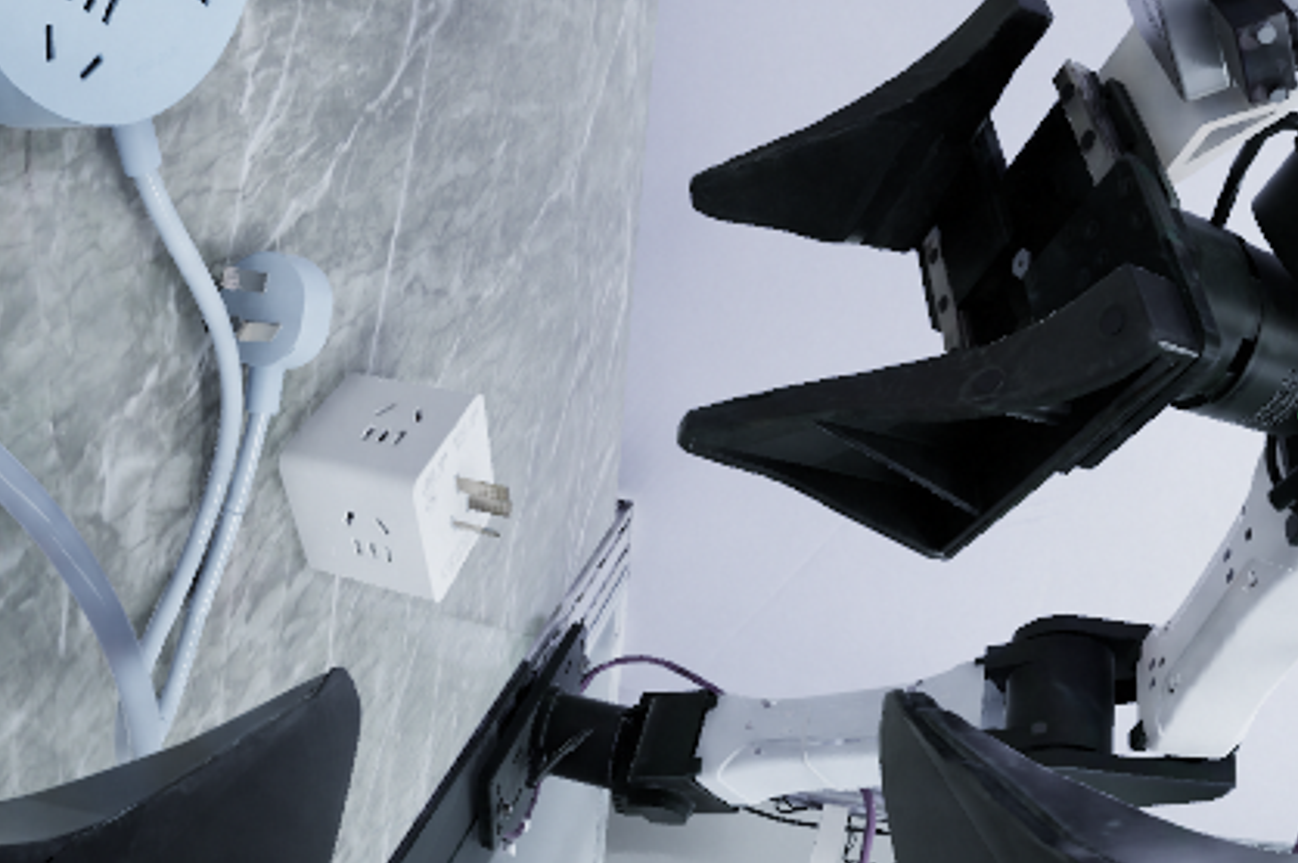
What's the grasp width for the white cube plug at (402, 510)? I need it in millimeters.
Looks like 90 mm.
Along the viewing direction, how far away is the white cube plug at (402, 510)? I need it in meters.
Around 0.315 m.
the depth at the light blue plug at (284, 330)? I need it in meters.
Its depth is about 0.267 m.
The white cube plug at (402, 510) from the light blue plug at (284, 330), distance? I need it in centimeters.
I'd say 7.8 cm.
